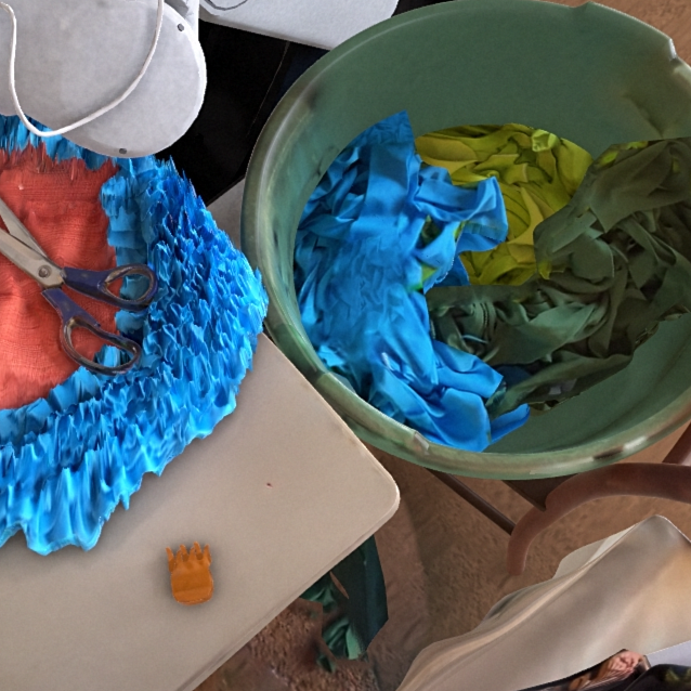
- Say the depth of the scissors at (27,253).
[1] 170.4 centimeters [2] 22.5 centimeters [3] 86.7 centimeters [4] 44.2 centimeters
- 3
- How far apart are the surface at (168,114) and the wooden chair at (682,481) in real space, point to point?
[1] 88.8 centimeters [2] 48.5 centimeters
- 2
- The wooden chair at (682,481) closer than the surface at (168,114)?
[1] No [2] Yes
- 1
- How far does the surface at (685,418) lie from the point of view of this shot?
[1] 13.2 centimeters [2] 24.8 centimeters [3] 46.7 centimeters [4] 87.7 centimeters
- 4
